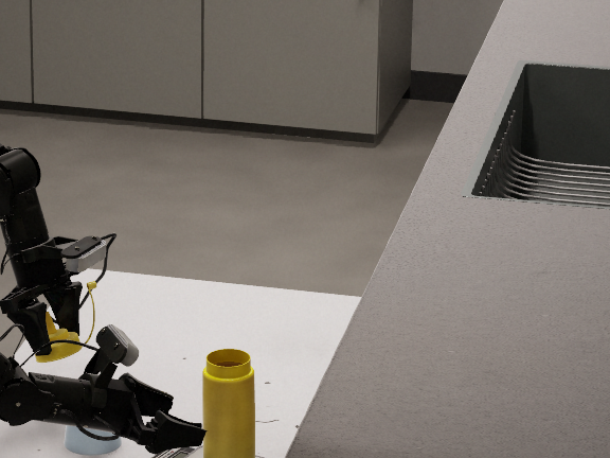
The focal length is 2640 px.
the depth at pixel 45,411?
1: 6.18 m 2: 24.21 m 3: 12.23 m 4: 3.12 m
=> 4
What is the depth value of pixel 401,259?
1: 2.18 m 2: 3.81 m
=> 2
9 m — is pixel 417,241 closer than that to the camera?
1: Yes 2: No
=> 1
Of the two, pixel 596,95 and pixel 506,383, which is closest to the camera?
1: pixel 506,383 2: pixel 596,95
=> 1
8 m: is pixel 512,452 farther than that from the camera?
1: No 2: Yes
=> 1
What depth would a depth sensor at the camera report for pixel 35,213?
1: 6.99 m 2: 3.38 m
=> 2
